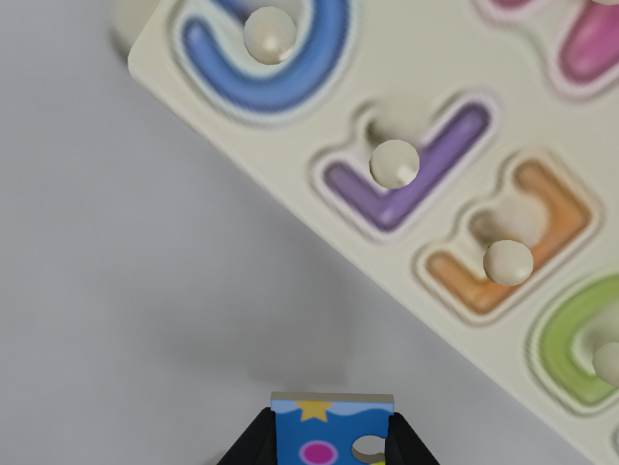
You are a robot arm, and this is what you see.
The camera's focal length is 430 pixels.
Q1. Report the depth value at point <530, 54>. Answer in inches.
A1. approx. 3.6 inches

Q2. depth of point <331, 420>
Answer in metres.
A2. approx. 0.100 metres

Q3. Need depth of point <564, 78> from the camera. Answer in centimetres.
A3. approx. 9.4 centimetres

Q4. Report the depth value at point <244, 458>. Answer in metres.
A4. approx. 0.078 metres

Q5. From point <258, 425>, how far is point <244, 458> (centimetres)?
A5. approx. 1.3 centimetres

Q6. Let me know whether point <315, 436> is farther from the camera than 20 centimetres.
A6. nope

